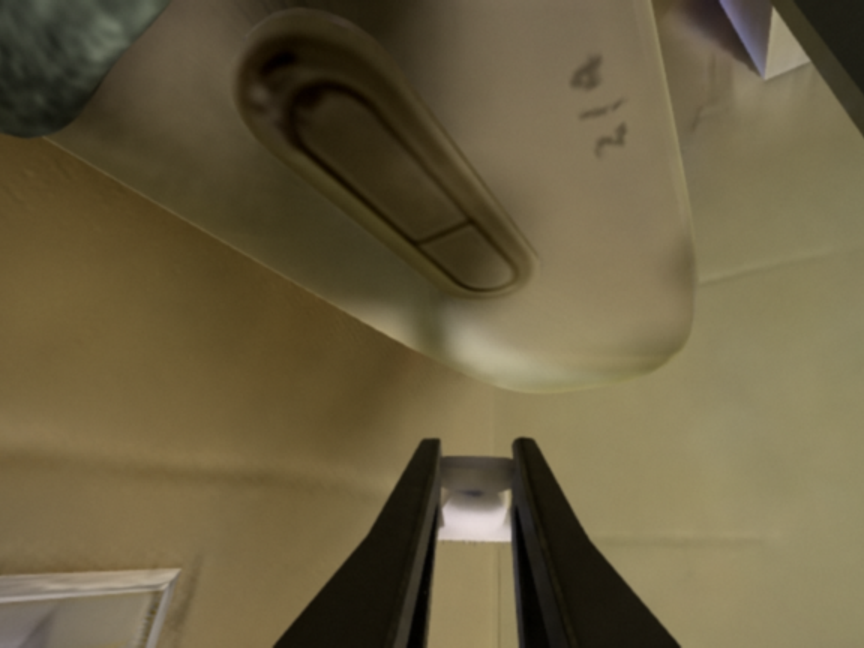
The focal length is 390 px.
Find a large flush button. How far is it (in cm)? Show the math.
Position in the image: (333, 137)
Edges: (302, 91), (443, 232)
Apparent size = √((443 - 302)² + (232 - 91)²) = 199 px
True size ≈ 5.5 cm
Depth = focal length · true size / apparent size = 390 · 5.5 / 199 = 10.8 cm
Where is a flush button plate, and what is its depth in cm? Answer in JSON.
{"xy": [314, 38], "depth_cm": 8.1}
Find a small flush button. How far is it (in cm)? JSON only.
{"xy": [477, 269], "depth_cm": 15.0}
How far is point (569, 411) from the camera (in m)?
0.509
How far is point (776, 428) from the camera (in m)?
0.391
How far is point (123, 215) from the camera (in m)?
0.226
